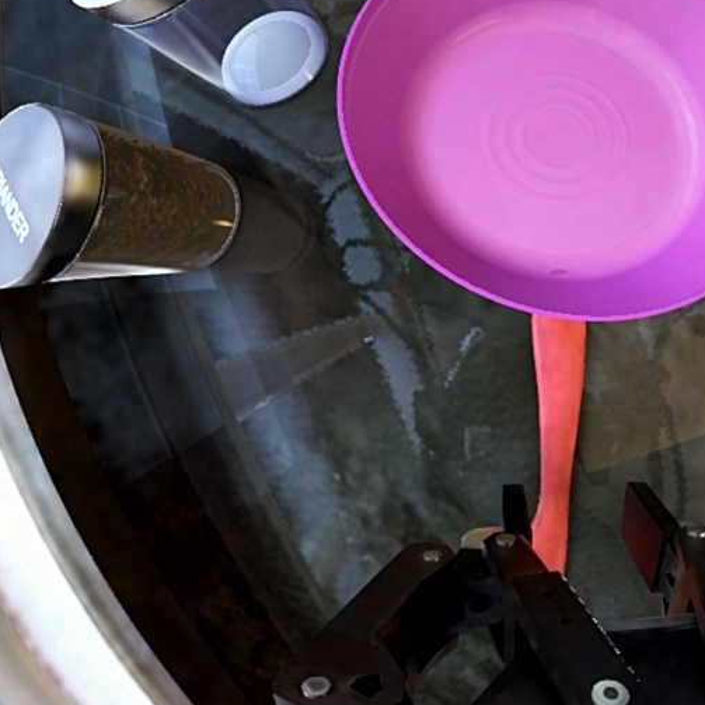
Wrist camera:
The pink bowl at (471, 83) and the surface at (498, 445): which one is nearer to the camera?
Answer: The pink bowl at (471, 83) is closest.
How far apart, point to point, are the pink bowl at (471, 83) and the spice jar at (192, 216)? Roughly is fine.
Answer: About 10 centimetres apart.
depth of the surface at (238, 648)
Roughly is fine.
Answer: 21 centimetres from the camera.
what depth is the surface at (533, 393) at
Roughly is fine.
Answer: The surface at (533, 393) sits about 17 centimetres away.
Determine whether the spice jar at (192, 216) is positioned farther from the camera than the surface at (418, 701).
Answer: no
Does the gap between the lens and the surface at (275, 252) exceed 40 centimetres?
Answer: no
